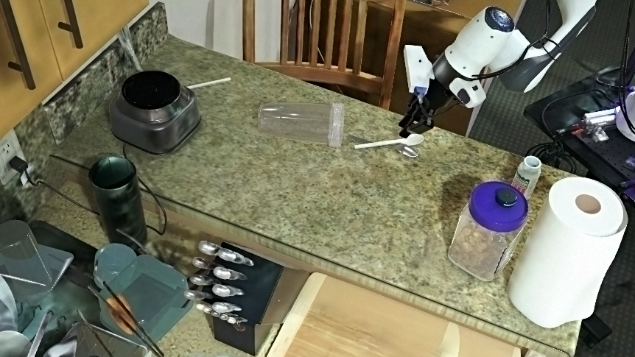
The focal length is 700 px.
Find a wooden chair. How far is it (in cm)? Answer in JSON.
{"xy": [320, 73], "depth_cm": 220.9}
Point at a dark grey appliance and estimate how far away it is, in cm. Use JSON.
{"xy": [151, 110], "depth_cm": 149.2}
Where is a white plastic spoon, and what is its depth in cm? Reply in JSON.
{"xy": [410, 140], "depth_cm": 168.1}
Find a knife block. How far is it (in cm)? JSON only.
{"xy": [270, 299], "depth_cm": 127.5}
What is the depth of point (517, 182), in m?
1.567
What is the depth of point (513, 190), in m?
1.377
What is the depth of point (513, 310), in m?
1.403
